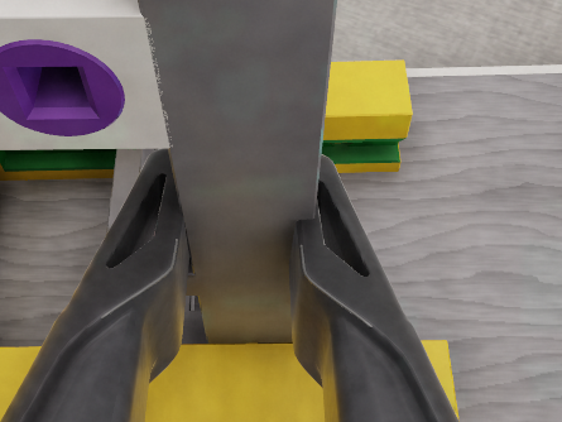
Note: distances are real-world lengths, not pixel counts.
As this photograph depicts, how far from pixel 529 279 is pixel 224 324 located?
6.9cm

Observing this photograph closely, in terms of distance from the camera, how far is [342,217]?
0.085 metres

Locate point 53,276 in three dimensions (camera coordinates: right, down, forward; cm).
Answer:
(-4.8, 1.4, 14.5)

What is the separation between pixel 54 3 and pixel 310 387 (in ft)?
0.244

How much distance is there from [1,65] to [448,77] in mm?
132

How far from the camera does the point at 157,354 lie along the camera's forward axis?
0.080 m

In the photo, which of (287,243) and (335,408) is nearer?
(335,408)

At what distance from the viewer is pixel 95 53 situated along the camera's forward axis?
0.061 m

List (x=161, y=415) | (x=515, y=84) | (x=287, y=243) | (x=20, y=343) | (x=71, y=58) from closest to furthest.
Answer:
(x=71, y=58)
(x=287, y=243)
(x=161, y=415)
(x=20, y=343)
(x=515, y=84)

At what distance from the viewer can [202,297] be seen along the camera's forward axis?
0.336ft

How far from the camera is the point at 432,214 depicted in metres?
0.153

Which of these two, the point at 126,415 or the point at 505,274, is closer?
the point at 126,415

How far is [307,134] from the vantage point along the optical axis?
0.233 ft

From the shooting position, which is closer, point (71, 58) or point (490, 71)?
point (71, 58)

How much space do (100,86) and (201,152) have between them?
0.044 feet

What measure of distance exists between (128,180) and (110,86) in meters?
0.082

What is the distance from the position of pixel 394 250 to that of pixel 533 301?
29 mm

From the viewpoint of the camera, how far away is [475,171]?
15.9 centimetres

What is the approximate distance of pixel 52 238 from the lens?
0.150 m

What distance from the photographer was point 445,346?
11.6 cm

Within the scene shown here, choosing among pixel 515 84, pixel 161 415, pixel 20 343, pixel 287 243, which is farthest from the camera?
pixel 515 84

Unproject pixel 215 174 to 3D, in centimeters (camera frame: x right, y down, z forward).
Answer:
(-0.7, -0.4, 7.6)

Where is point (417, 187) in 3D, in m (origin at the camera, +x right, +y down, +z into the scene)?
(0.030, -0.005, 0.157)
